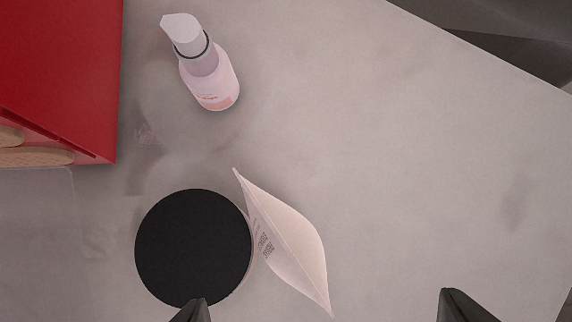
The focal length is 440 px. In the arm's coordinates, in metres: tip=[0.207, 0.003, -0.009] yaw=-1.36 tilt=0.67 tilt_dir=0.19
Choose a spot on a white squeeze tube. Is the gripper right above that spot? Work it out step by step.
White squeeze tube: at (297, 253)
Spot straight below the gripper: (313, 289)
Offset right in the image ≈ -0.006 m
Offset up in the image ≈ 0.015 m
Image right, in the arm's axes = (cos(yaw), sin(yaw)) = (cos(-1.36), sin(-1.36)) = (0.209, -0.978)
Image up, in the arm's axes = (-sin(yaw), cos(yaw)) = (0.978, 0.209)
Move = offset right × image right + offset up × image up = -0.006 × (0.209, -0.978) + 0.015 × (0.978, 0.209) = (0.013, 0.009) m
Goal = tip + move = (0.207, 0.003) + (0.013, 0.009) = (0.220, 0.012) m
Distance to move = √(0.013² + 0.009²) = 0.016 m
Lined up (within 0.02 m)? 0.016 < 0.02, so yes
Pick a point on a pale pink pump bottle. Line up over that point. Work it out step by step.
Pale pink pump bottle: at (219, 87)
Spot straight below the gripper: (313, 289)
Offset right in the image ≈ -0.059 m
Offset up in the image ≈ 0.136 m
Image right, in the arm's axes = (cos(yaw), sin(yaw)) = (cos(-1.36), sin(-1.36)) = (0.209, -0.978)
Image up, in the arm's axes = (-sin(yaw), cos(yaw)) = (0.978, 0.209)
Move = offset right × image right + offset up × image up = -0.059 × (0.209, -0.978) + 0.136 × (0.978, 0.209) = (0.121, 0.086) m
Goal = tip + move = (0.207, 0.003) + (0.121, 0.086) = (0.328, 0.089) m
Distance to move = √(0.121² + 0.086²) = 0.148 m
Lined up before moving (within 0.02 m)? 0.148 ≥ 0.02, so no
